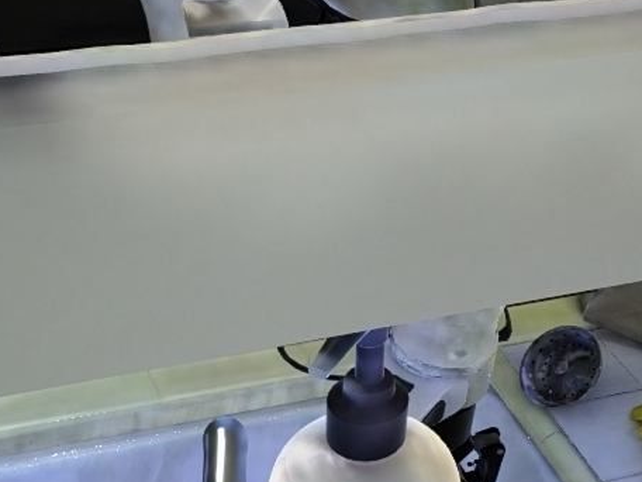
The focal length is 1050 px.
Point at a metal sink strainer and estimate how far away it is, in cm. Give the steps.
Pixel: (573, 355)
Edge pixels: (521, 386), (599, 347)
Apparent size = sqrt((599 - 521)^2 + (386 - 347)^2) = 87 px
Actual size ≈ 8.6 cm
Depth = focal length * actual size / apparent size = 1050 * 8.6 / 87 = 103.8 cm
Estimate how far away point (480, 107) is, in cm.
22.6
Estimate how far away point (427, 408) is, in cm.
81.3
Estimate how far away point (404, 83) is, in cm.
21.8
